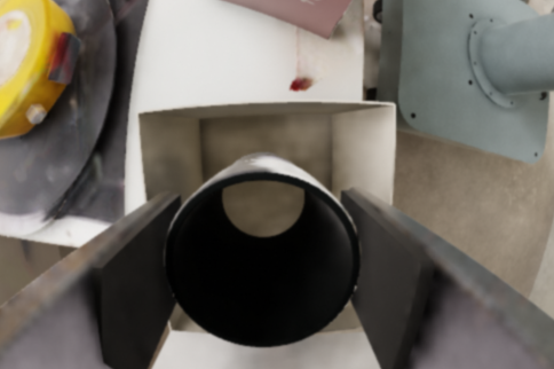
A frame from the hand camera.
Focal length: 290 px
Prompt: Report the yellow tape measure's offset above or below the gripper's aim line in the gripper's own frame.
Response: up: 8.0 cm

Prompt: For alignment with the yellow tape measure, would you move the gripper left or right?
Response: left

Prompt: I need the approach-axis distance from the fingertips to the yellow tape measure.
Response: 3.9 cm

